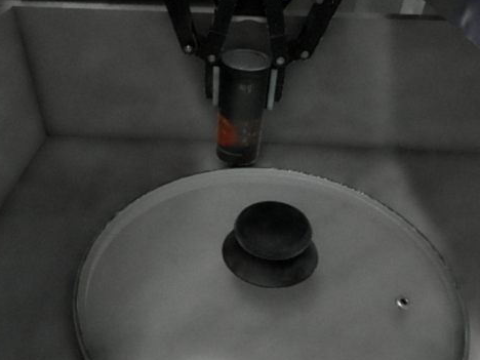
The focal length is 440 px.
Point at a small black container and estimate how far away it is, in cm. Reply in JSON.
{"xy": [234, 102], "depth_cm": 36.1}
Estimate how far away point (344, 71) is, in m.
0.390
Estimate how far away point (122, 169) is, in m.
0.401
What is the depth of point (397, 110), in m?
0.412
